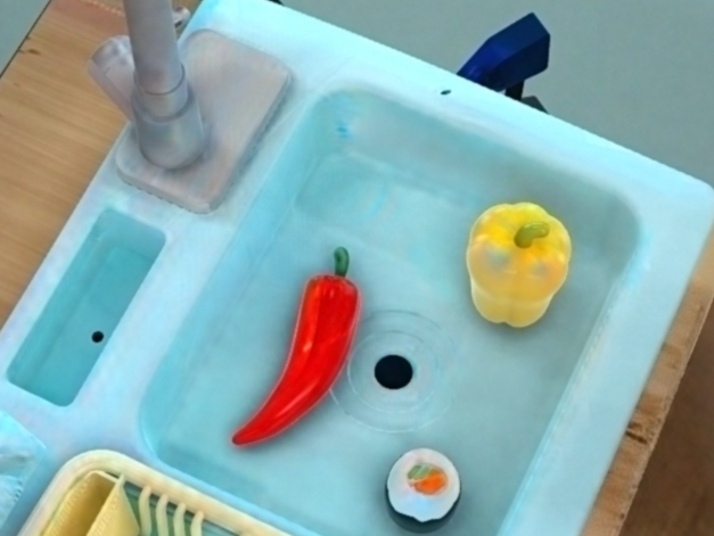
The distance between the camera and the yellow dish rack at (63, 530) comes out to 75 cm.
In camera coordinates, the yellow bell pepper at (517, 245) has a depth of 80 cm.
From where the picture was taken, the surface at (156, 198) is about 81 cm away.
In this image, the depth of the red pepper at (327, 339) is roughly 82 cm.
The camera sees the surface at (625, 320) at a depth of 79 cm.
The camera depth at the gray faucet at (221, 87) is 82 cm.
From the viewpoint of this photo, the surface at (112, 324) is 82 cm away.
